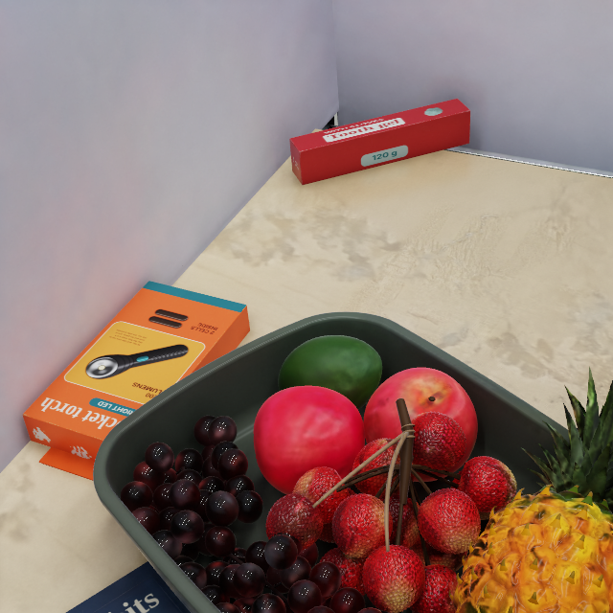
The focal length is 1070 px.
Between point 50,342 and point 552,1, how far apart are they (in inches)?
22.85

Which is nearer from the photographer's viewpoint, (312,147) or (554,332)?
(554,332)

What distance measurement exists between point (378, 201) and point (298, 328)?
0.28 m

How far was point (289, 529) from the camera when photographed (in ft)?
2.13

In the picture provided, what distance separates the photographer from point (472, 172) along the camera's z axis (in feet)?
3.52

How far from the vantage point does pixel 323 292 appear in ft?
3.07

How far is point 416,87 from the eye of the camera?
45.46 inches

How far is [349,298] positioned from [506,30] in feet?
1.14

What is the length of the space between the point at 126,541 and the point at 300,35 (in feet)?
1.88

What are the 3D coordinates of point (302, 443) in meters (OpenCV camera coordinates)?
(-0.003, 0.088, 0.689)

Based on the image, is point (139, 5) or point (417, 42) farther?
point (417, 42)

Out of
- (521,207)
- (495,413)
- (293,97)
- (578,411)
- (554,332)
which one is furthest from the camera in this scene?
(293,97)

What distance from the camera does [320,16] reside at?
111.8 centimetres

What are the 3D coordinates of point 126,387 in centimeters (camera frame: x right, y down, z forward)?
(-13.6, 6.1, 81.2)

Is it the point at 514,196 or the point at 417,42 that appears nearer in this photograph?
the point at 514,196

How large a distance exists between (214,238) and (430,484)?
1.213 feet

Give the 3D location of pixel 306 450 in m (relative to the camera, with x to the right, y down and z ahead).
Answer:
(0.000, 0.092, 0.689)

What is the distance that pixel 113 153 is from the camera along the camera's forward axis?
837 millimetres

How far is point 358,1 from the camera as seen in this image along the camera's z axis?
3.684 feet

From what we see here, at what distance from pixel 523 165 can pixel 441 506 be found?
0.53m

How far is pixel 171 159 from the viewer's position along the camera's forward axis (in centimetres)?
91.6

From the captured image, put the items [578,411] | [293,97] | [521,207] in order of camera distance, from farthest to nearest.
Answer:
[293,97] > [521,207] > [578,411]

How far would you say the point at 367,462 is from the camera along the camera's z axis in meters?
0.64
